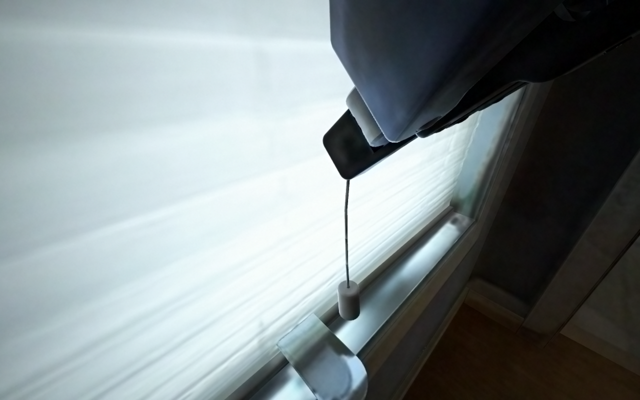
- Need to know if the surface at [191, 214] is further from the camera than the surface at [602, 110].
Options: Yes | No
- No
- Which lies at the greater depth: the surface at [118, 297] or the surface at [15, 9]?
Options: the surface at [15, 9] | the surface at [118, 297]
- the surface at [118, 297]
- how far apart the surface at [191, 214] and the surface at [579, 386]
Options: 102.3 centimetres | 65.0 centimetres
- 102.3 centimetres
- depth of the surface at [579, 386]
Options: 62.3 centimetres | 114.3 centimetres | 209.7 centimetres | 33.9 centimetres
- 62.3 centimetres
